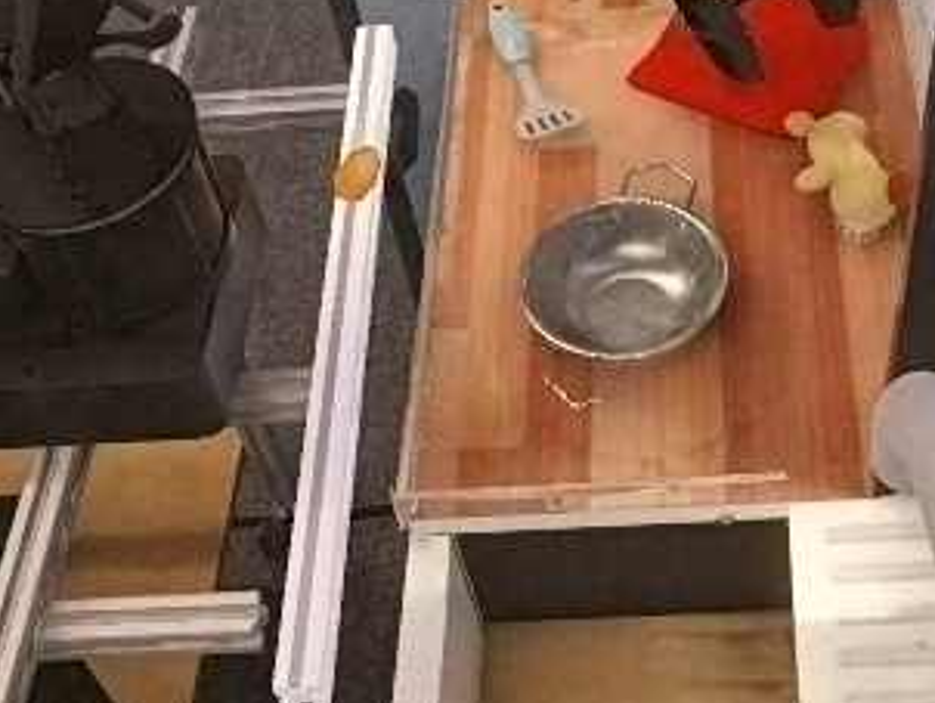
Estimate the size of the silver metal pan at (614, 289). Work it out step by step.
True span ≈ 9.5 cm
Opposite edges: (544, 334), (711, 226)
Span in pixels = √((711 − 544)² + (334 − 226)²) = 199 px
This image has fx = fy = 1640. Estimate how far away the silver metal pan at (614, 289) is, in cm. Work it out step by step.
Distance from the camera = focal length × true span / span in pixels = 1640 × 9.5 / 199 = 78.3 cm
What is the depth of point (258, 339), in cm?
144.3
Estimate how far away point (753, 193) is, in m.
0.817
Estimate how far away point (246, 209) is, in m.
0.791
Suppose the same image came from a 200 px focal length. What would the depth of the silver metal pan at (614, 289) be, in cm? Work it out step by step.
Distance from the camera = focal length × true span / span in pixels = 200 × 9.5 / 199 = 9.5 cm
